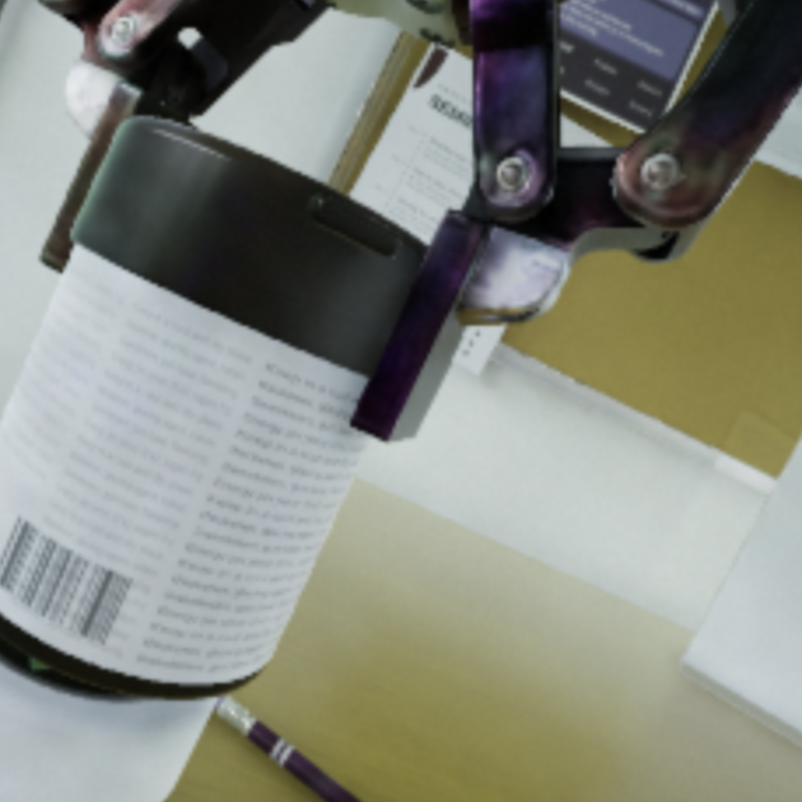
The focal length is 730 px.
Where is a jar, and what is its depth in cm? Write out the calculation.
Pixel: (92, 485)
Edges: (71, 675), (232, 322)
Size in the image = sqrt((232 - 71)^2 + (675 - 322)^2) = 388 px
Real size ≈ 5.7 cm
Depth = focal length * real size / size in the image = 730 * 5.7 / 388 = 10.7 cm
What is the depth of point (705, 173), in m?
0.10
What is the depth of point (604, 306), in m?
0.78
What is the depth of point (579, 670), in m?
0.50
